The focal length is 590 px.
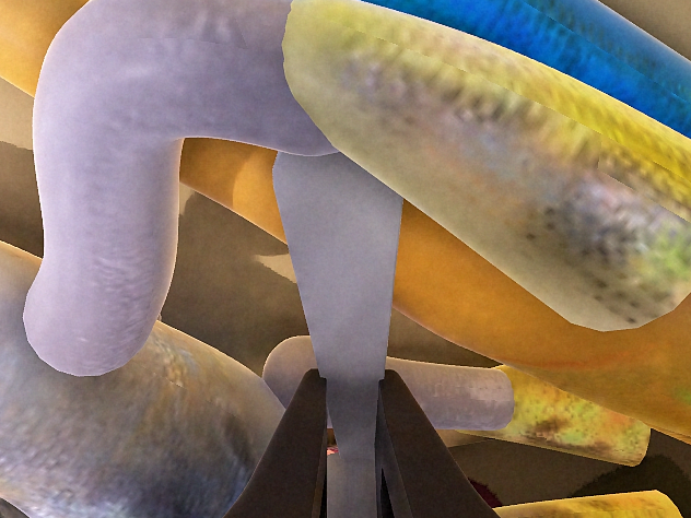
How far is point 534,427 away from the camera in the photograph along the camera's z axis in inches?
5.37

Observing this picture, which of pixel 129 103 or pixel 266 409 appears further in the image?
pixel 266 409

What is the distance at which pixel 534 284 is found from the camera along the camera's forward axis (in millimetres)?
53

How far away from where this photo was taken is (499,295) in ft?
0.258

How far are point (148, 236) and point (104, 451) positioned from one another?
0.046m

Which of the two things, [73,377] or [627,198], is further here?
[73,377]

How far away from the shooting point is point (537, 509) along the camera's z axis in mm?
125

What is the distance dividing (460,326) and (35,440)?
0.211 ft

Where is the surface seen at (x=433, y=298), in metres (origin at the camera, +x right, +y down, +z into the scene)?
(0.012, 0.005, 0.080)

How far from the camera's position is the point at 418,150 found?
46 millimetres

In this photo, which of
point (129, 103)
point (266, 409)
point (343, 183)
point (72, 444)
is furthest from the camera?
point (266, 409)

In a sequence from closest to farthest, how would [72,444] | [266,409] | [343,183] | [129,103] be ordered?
[129,103] → [343,183] → [72,444] → [266,409]

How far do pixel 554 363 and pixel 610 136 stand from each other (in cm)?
4.5

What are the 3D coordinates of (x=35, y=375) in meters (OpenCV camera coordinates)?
(-0.045, 0.017, 0.085)

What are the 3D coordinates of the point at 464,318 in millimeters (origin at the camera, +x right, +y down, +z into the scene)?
(16, 8, 82)

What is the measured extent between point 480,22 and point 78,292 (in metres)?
0.054

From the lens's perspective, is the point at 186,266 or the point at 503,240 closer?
the point at 503,240

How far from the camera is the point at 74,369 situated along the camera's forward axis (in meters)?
0.081

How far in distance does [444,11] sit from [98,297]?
1.97 inches

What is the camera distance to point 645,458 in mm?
176

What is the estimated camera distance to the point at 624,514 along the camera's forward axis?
0.393ft

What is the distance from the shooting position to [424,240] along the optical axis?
0.249 ft
